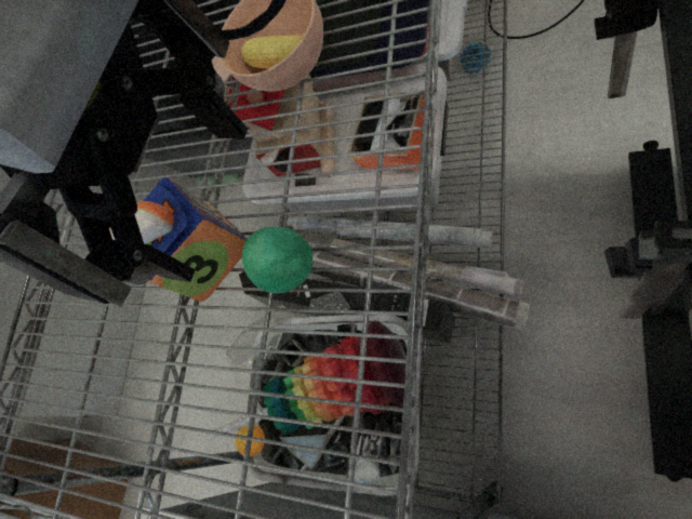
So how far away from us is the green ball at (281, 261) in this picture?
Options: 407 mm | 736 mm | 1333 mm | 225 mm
407 mm

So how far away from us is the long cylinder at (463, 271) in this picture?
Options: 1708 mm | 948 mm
948 mm

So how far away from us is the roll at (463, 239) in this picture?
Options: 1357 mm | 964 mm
964 mm

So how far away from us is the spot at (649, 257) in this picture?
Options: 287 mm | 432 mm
287 mm

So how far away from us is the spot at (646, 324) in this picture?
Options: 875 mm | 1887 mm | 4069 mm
875 mm

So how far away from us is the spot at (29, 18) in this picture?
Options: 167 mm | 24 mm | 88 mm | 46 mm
88 mm

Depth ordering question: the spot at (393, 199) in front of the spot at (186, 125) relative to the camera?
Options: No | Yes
Yes

